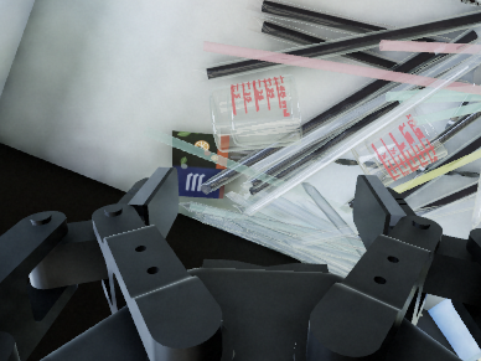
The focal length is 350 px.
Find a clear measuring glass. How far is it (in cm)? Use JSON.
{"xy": [264, 111], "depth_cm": 20.1}
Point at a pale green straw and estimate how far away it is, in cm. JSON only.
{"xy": [242, 169], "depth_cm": 25.0}
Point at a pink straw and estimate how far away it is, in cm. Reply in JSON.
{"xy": [216, 50], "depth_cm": 20.2}
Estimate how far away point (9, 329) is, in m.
0.079
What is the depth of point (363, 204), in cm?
13.7
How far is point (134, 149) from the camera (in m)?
0.253
